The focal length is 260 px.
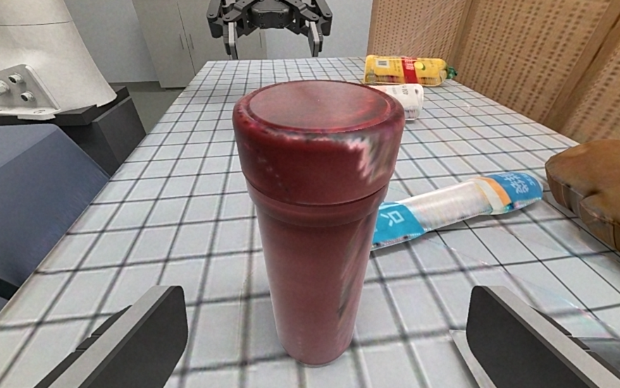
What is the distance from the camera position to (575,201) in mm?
264

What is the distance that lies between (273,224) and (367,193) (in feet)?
0.125

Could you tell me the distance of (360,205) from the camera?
3.53 inches

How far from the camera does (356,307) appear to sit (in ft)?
0.494

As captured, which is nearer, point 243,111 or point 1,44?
point 243,111

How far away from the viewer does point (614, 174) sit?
236mm

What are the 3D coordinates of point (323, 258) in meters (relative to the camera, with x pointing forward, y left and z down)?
(0.105, -0.005, 0.026)

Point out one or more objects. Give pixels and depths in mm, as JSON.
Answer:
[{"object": "yellow cylindrical container", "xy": [374, 72], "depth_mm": 645}]

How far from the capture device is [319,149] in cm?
7.1

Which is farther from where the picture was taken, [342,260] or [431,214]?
[431,214]

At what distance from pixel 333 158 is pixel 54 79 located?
0.631m

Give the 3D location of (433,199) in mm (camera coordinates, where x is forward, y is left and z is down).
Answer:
(252, -120, 5)

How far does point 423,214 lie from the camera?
0.246m

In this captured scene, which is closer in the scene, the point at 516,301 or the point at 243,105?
the point at 516,301

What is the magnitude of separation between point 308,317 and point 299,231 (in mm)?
62

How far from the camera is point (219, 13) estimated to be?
0.310 m

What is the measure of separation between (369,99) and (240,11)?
0.290 metres

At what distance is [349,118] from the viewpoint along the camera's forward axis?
0.080 metres
